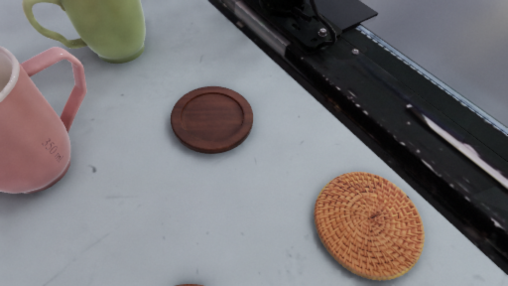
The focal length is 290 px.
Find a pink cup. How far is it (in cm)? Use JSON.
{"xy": [41, 143], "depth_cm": 22.4}
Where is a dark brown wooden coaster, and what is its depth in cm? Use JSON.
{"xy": [200, 119], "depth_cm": 31.7}
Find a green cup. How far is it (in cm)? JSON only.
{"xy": [123, 28], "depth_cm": 32.2}
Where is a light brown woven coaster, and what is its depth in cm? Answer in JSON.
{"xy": [393, 244], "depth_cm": 25.4}
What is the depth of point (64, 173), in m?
0.277
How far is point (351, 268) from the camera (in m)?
0.242
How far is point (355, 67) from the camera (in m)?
0.389
